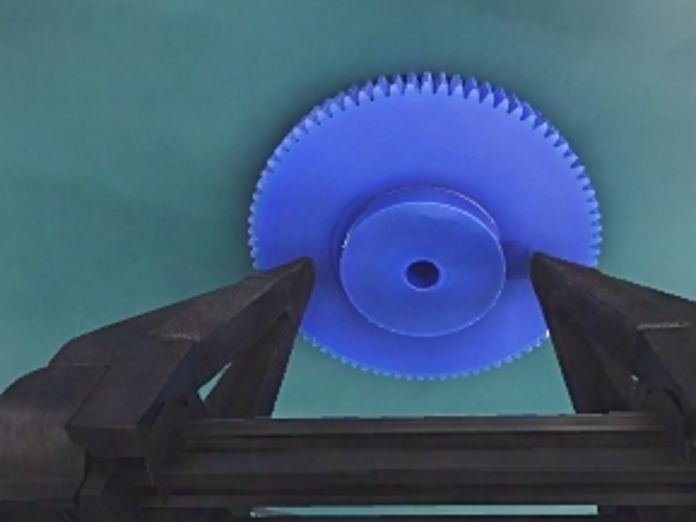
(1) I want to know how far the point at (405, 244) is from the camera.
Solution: 15 centimeters, roughly.
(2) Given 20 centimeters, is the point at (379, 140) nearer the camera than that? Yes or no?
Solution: Yes
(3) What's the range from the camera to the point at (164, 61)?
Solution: Estimated at 16 centimeters.
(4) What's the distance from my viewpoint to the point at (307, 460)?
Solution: Approximately 8 centimeters.
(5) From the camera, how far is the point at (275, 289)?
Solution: The point at (275, 289) sits about 13 centimeters away.
